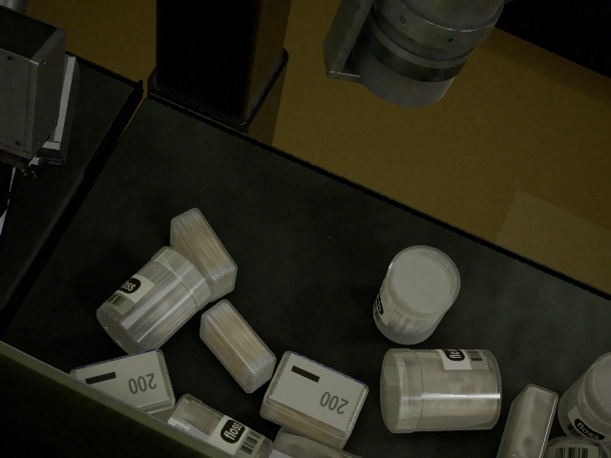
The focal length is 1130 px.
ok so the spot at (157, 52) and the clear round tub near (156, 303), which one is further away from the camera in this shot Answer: The spot at (157, 52).
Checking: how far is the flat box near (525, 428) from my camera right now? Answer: 94 cm.
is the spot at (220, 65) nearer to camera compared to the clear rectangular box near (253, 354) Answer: No.
